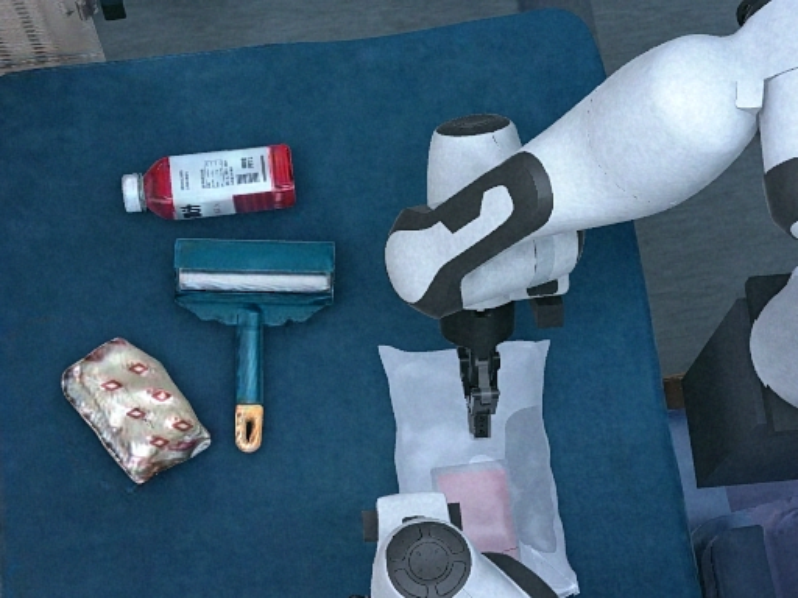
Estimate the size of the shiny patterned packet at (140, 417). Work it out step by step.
Physical size ~ 14.5 cm
Edge pixels: (93, 352), (174, 465)
Size in the image = sqrt((174 - 93)**2 + (465 - 352)**2) = 139 px
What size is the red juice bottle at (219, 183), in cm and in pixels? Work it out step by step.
Physical size ~ 16.5 cm
Edge pixels: (138, 192), (293, 175)
Size in the image = sqrt((293 - 138)**2 + (192 - 175)**2) = 156 px
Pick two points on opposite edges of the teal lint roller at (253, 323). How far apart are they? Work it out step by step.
Physical size ~ 22.1 cm
Edge pixels: (250, 451), (255, 240)
Size in the image = sqrt((255 - 250)**2 + (451 - 240)**2) = 211 px
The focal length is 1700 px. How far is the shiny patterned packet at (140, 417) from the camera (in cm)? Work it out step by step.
Distance = focal length * physical size / size in the image = 1700 * 14.5 / 139 = 177.3 cm
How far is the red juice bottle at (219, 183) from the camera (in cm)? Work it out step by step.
Distance = focal length * physical size / size in the image = 1700 * 16.5 / 156 = 179.8 cm
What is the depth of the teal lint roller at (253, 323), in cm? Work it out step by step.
Distance = focal length * physical size / size in the image = 1700 * 22.1 / 211 = 178.1 cm
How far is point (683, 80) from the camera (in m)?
1.188
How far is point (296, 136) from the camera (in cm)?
188.2
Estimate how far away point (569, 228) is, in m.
1.332
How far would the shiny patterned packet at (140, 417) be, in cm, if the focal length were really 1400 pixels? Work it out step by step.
Distance = focal length * physical size / size in the image = 1400 * 14.5 / 139 = 146.0 cm
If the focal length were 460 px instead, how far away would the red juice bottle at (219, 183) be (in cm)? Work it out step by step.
Distance = focal length * physical size / size in the image = 460 * 16.5 / 156 = 48.7 cm
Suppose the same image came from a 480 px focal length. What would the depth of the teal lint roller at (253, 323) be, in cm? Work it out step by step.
Distance = focal length * physical size / size in the image = 480 * 22.1 / 211 = 50.3 cm
